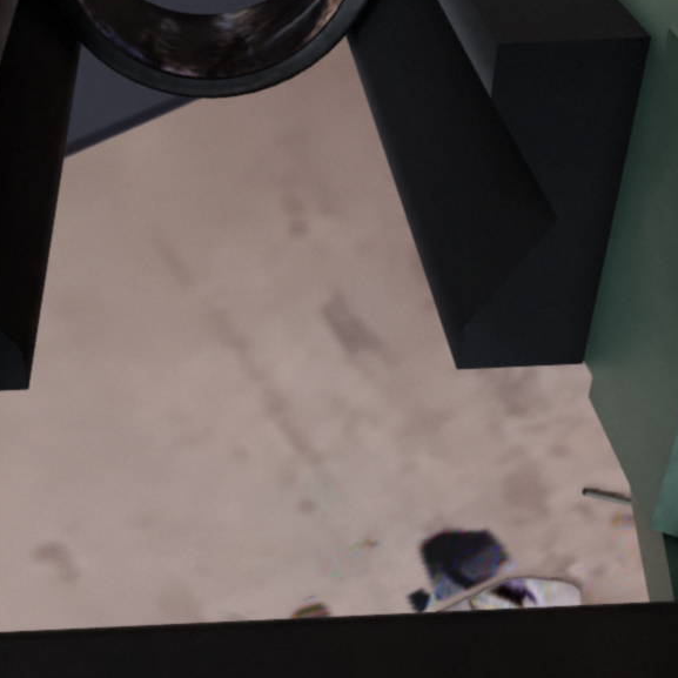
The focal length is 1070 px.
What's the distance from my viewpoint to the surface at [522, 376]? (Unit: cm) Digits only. 63.1
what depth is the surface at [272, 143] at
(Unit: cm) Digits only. 51.0
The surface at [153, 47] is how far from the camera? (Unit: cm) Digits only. 9.6
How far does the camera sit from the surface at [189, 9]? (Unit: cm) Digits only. 23.1
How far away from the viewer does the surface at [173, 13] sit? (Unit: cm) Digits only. 10.4
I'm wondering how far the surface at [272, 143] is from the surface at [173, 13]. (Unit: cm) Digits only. 41.1
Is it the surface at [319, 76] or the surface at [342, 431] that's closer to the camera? surface at [319, 76]
